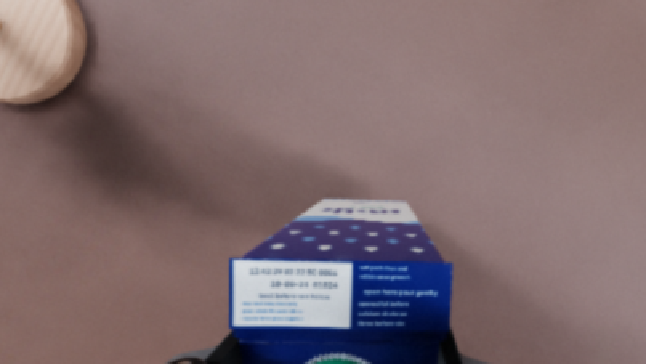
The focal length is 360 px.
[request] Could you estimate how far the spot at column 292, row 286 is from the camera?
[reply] 12.6 centimetres.
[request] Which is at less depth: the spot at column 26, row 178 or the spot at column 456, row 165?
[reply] The spot at column 456, row 165.
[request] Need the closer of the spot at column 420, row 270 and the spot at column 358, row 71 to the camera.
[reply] The spot at column 420, row 270.
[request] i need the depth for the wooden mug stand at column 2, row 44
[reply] 40.5 centimetres.
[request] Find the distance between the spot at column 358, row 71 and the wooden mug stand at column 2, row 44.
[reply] 32.1 centimetres.
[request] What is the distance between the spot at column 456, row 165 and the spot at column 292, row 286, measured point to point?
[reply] 28.6 centimetres.
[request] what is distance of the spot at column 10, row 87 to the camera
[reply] 40.8 centimetres.
